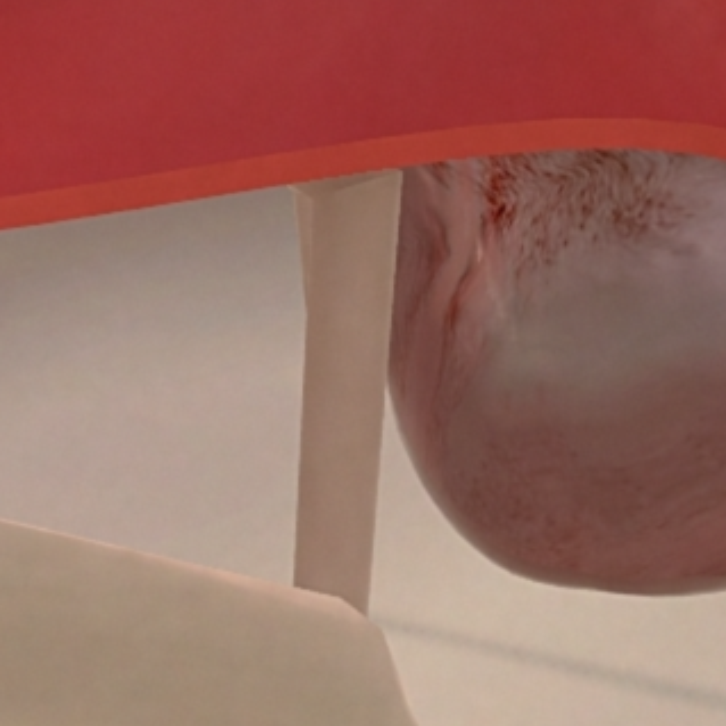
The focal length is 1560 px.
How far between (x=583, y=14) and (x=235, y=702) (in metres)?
0.174

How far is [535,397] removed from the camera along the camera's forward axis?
0.467 m

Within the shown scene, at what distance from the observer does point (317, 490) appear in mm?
323

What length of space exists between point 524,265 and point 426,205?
65 mm

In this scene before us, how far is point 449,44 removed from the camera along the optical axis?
0.253 m

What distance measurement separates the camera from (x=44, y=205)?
23.4 cm

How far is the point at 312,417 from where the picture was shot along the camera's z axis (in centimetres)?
31.3

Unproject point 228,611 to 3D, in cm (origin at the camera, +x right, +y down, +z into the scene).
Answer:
(-1.0, 1.8, 11.7)

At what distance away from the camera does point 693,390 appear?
45.3 centimetres

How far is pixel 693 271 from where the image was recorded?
1.581 ft

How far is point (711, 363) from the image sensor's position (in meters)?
0.458

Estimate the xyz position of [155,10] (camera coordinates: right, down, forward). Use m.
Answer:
(-0.041, -0.070, 0.311)

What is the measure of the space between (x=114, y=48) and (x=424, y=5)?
0.208 ft

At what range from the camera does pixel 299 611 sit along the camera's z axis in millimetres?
124

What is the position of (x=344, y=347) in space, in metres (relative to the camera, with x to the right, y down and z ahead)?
(-0.003, -0.003, 0.302)
